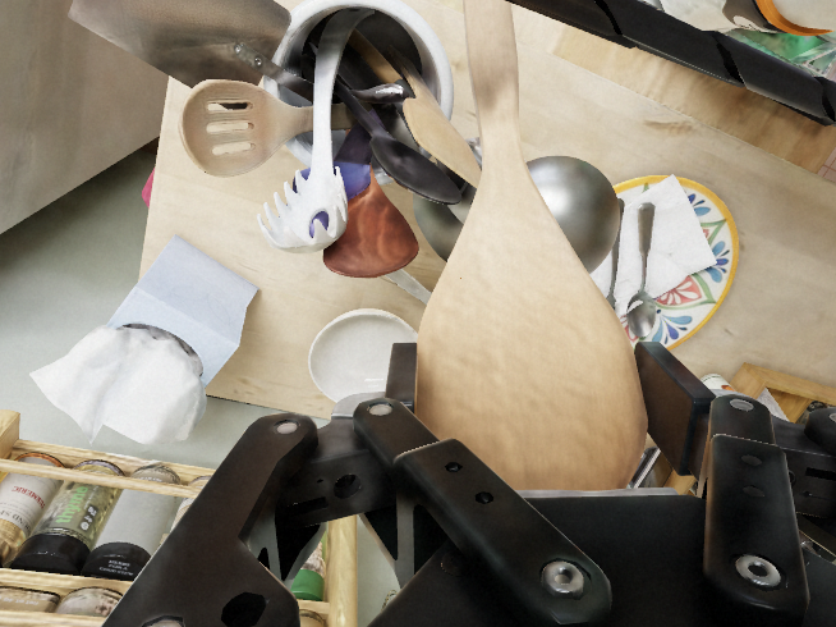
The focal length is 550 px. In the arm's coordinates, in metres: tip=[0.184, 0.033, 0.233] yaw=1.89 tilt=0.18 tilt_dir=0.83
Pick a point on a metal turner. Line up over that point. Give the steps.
Metal turner: pixel (215, 9)
Where the gripper would land: (424, 144)
Offset right in the image ≈ -0.138 m
Offset up in the image ≈ 0.091 m
Image right, in the arm's axes = (cos(yaw), sin(yaw)) = (cos(1.89), sin(1.89)) = (-0.314, 0.949)
Image up, in the arm's axes = (-sin(yaw), cos(yaw)) = (-0.949, -0.314)
Move = offset right × image right + offset up × image up = -0.138 × (-0.314, 0.949) + 0.091 × (-0.949, -0.314) = (-0.043, -0.160) m
Target = tip + move = (0.184, 0.033) + (-0.043, -0.160) = (0.141, -0.127) m
Length of the move = √((-0.043)² + (-0.160)²) = 0.166 m
Lined up before moving (within 0.02 m)? 0.166 ≥ 0.02, so no
